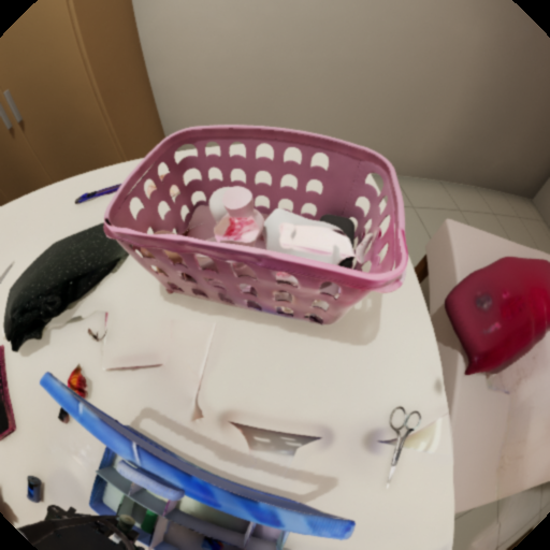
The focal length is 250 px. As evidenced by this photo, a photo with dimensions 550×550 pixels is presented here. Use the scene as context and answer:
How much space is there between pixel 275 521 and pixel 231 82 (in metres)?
1.450

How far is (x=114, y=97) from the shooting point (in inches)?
25.47

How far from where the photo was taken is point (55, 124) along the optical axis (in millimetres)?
568

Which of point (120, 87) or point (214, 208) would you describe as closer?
point (214, 208)

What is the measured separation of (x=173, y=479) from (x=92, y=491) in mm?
204

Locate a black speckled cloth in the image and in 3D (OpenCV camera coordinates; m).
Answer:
[84, 261], at (-0.272, -0.019, 0.285)

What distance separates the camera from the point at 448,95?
983mm

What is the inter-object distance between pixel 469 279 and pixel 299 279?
57.9 centimetres

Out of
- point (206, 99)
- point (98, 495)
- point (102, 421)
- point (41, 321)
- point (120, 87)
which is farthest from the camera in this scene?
point (206, 99)

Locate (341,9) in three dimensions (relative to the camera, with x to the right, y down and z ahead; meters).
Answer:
(0.304, -1.225, 0.652)

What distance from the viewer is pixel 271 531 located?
0.506 ft

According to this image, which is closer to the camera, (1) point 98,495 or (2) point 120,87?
(1) point 98,495

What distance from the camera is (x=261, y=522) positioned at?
2.88 inches

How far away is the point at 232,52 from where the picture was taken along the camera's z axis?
85.2cm

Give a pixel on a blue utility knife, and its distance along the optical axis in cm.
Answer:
(92, 194), 37.9 cm

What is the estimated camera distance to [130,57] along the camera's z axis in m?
0.667

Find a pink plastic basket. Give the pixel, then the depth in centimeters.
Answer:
[344, 181], 26.3 centimeters

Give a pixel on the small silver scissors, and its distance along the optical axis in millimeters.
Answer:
(393, 464), 185 millimeters

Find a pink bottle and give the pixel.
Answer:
(244, 223)

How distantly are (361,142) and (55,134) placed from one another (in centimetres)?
163.3

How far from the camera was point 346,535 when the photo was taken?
6.7 cm

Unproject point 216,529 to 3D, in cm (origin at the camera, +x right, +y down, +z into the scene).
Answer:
(-5.7, 24.6, 14.8)
